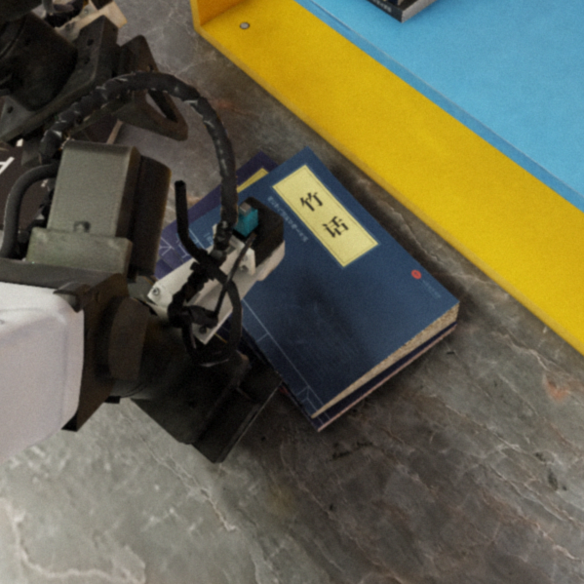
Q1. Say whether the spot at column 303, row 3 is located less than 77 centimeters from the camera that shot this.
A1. yep

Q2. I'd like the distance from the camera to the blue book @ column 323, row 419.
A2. 53.4 centimeters

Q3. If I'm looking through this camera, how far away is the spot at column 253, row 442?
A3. 54.9 centimeters

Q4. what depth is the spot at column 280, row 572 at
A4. 50.8 centimeters

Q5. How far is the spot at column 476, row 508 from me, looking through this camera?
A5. 52.8 centimeters

